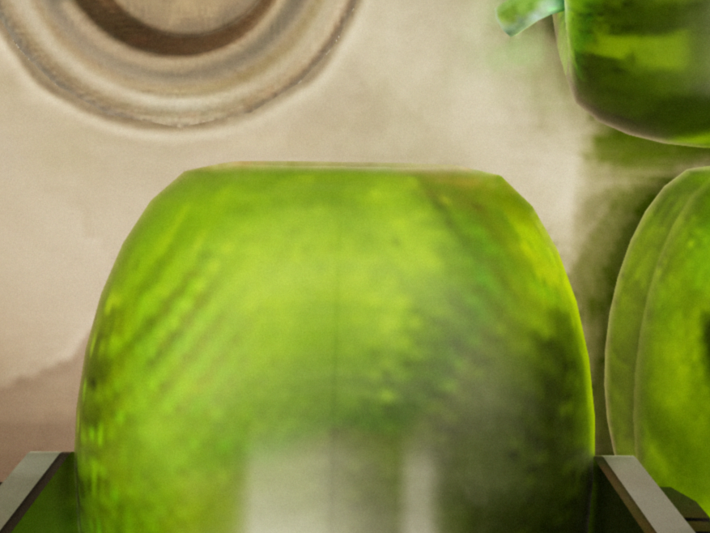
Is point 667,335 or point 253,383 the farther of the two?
point 667,335

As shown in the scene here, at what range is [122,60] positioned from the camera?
0.260 metres

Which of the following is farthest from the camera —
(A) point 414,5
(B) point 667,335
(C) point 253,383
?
(A) point 414,5

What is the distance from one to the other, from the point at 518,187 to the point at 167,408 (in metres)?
0.164

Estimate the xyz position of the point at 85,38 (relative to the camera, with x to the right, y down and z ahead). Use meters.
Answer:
(-0.079, -0.067, 0.258)

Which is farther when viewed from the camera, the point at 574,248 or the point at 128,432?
the point at 574,248

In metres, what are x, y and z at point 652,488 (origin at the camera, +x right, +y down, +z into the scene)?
(0.042, 0.032, 0.129)

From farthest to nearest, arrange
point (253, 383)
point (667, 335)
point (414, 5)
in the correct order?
1. point (414, 5)
2. point (667, 335)
3. point (253, 383)

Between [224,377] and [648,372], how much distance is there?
0.406ft

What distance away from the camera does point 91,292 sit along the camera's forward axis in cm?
26.3

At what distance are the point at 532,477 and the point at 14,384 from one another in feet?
0.624

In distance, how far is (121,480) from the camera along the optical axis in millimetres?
124

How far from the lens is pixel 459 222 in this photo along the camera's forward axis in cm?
12.4

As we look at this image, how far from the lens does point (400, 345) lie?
118mm

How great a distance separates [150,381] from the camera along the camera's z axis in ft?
0.397

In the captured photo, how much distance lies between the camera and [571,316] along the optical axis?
0.133m

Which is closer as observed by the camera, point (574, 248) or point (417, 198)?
point (417, 198)

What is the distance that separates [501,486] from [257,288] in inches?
1.65

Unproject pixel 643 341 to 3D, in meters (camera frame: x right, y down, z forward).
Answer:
(0.067, 0.017, 0.210)

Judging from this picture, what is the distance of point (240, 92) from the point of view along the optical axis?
264 mm

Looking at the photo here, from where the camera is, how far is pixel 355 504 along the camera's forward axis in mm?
119

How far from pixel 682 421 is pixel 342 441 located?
0.356 ft

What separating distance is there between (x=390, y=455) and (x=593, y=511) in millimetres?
41
